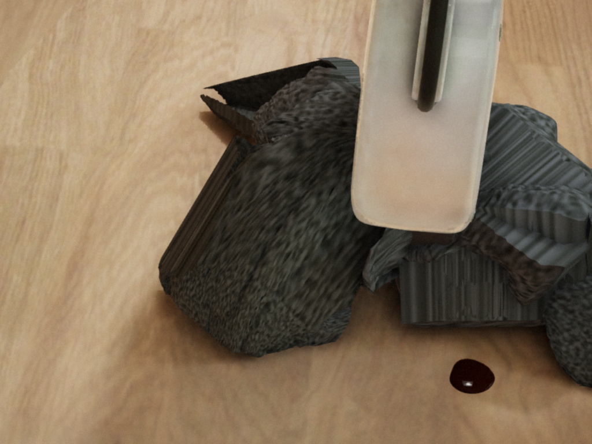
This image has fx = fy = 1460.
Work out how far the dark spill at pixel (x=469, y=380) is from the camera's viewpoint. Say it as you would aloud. Fifty-two centimetres.
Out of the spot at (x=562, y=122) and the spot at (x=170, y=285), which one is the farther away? The spot at (x=562, y=122).
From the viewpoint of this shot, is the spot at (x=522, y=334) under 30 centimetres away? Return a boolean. False
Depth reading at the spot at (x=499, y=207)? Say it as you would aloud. Fifty centimetres.
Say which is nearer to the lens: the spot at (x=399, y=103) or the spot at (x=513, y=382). The spot at (x=399, y=103).
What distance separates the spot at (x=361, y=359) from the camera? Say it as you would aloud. Fifty-two centimetres.
